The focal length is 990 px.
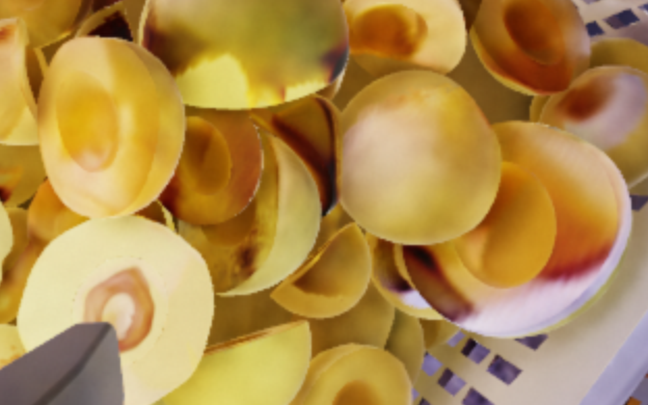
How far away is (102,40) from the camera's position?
0.33 metres

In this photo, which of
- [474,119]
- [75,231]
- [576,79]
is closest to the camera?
[75,231]

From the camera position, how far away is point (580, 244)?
362mm

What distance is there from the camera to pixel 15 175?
402 millimetres

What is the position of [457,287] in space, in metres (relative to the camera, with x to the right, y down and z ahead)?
(0.052, 0.033, 0.386)

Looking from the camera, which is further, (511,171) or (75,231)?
(511,171)

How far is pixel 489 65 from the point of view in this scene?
1.356ft

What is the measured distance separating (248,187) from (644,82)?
0.565 ft

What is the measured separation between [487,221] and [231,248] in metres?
0.11

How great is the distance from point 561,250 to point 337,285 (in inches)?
3.48

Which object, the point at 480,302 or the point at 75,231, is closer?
the point at 75,231

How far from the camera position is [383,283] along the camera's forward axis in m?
0.42

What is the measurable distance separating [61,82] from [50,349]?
0.853ft

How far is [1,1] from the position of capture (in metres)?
0.37

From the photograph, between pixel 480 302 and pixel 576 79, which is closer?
pixel 480 302

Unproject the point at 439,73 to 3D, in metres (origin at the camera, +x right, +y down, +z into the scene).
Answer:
(0.045, -0.051, 0.386)

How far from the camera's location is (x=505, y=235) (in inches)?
15.56

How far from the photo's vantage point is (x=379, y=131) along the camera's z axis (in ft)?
1.19

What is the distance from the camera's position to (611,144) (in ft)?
1.29

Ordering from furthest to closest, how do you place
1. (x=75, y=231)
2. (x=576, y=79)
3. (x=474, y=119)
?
(x=576, y=79), (x=474, y=119), (x=75, y=231)

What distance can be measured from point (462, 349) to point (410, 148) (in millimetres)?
137

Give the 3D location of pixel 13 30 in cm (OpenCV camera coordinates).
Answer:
(-10.8, -6.0, 34.2)

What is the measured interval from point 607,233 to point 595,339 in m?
0.04
